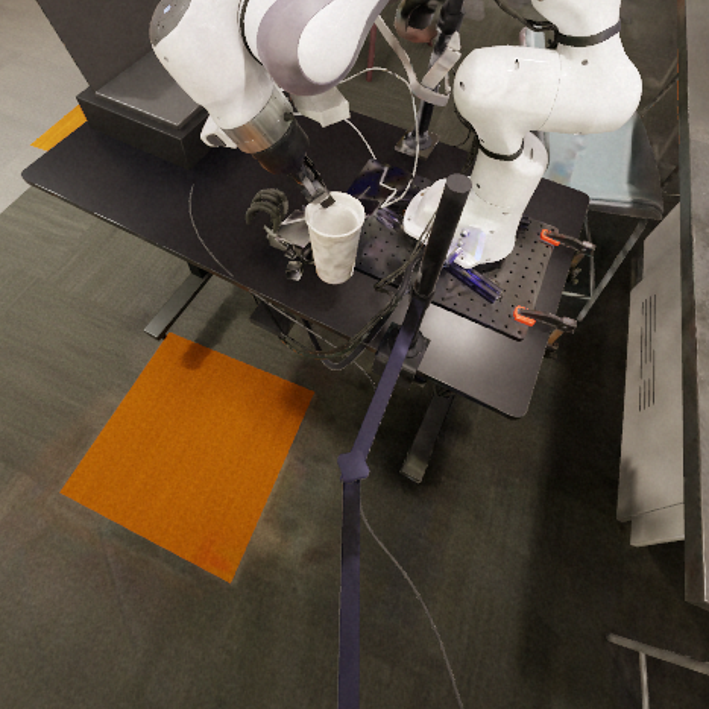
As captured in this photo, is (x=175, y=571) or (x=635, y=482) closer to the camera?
(x=175, y=571)

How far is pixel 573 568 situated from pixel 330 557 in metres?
0.727

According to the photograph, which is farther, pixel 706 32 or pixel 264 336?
pixel 264 336

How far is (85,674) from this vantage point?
1405mm

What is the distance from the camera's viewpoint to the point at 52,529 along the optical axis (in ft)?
4.996

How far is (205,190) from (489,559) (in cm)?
134.4

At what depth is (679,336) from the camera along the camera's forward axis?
157.4 cm

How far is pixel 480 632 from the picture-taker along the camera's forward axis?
59.84 inches

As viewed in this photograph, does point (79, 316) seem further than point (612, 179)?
Yes

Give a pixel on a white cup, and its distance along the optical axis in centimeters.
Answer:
(333, 225), 75.9 centimeters

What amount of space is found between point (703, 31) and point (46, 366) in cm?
235.5

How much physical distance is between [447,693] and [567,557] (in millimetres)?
507

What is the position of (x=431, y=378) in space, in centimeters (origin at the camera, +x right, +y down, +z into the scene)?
(13.3, 2.7, 87.9)

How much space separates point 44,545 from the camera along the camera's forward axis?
150.5 cm

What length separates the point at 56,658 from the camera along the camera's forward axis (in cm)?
141.2

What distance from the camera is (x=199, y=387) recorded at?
1.726 meters

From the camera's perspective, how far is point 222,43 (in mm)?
425

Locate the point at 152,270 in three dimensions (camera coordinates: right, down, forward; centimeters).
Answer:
(-85.3, -37.1, 190.3)
